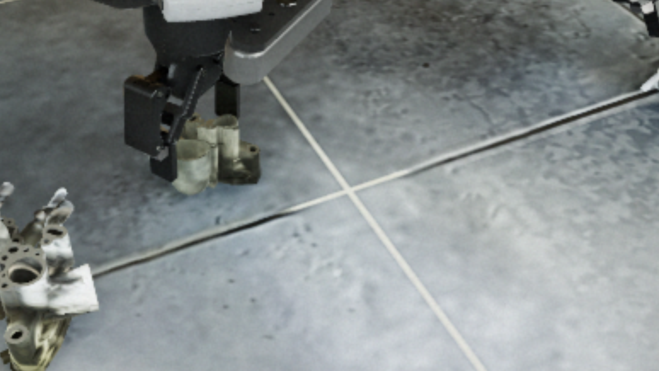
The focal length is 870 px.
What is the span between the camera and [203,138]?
0.717m

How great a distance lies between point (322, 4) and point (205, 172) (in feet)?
0.598

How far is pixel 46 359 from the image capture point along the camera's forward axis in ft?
1.986

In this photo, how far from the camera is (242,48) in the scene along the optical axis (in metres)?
0.552

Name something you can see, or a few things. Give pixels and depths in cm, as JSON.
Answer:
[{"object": "carburettor", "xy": [2, 251], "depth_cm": 60.5}]

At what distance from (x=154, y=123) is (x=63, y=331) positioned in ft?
0.533

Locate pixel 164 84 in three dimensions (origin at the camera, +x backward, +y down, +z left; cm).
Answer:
(-63.3, -7.4, 12.2)

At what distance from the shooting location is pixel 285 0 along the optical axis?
58.4 cm

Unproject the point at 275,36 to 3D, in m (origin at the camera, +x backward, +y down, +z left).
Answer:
(-0.563, -0.097, 0.036)

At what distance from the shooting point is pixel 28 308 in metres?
0.589

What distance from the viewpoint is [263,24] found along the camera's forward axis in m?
0.567

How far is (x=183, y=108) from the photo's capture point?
0.651m

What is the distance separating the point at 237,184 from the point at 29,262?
0.673ft

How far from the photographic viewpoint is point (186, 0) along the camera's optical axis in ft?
1.747
